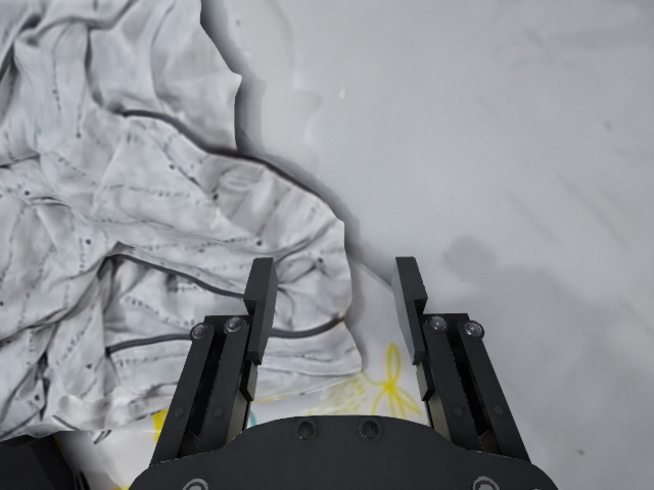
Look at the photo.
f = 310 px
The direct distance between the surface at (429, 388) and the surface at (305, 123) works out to 12.9 centimeters.
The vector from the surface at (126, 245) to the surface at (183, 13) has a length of 11.2 centimeters.
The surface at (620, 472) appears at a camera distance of 15.6 centimeters.
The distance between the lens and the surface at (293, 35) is 15.6 centimeters.
